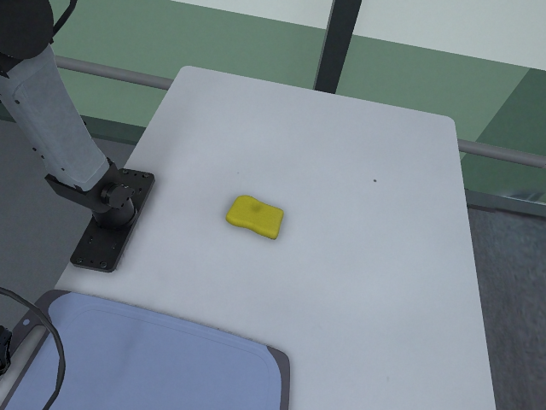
### please estimate depth for the yellow sponge seen at x=247, y=212
Tell me briefly.
Depth: 66.2 centimetres.

### please estimate depth for the spot at x=467, y=283
Tell me briefly.
Depth: 64.1 centimetres.

### please estimate depth for the spot at x=467, y=319
Tell me briefly.
Depth: 60.3 centimetres.

### please estimate depth for the spot at x=111, y=301
Tell me briefly.
Depth: 56.0 centimetres.

### please estimate depth for the spot at x=323, y=214
Tell me briefly.
Depth: 69.8 centimetres.

### please estimate depth for the spot at x=452, y=340
Tell me briefly.
Depth: 58.1 centimetres.

### From the camera, how far is the spot at x=440, y=288? Tell me briefly.
It's about 63.1 centimetres away.

### Along the viewing direction, how far away is the spot at x=345, y=375? Tell me briefly.
It's roughly 53.7 centimetres from the lens.

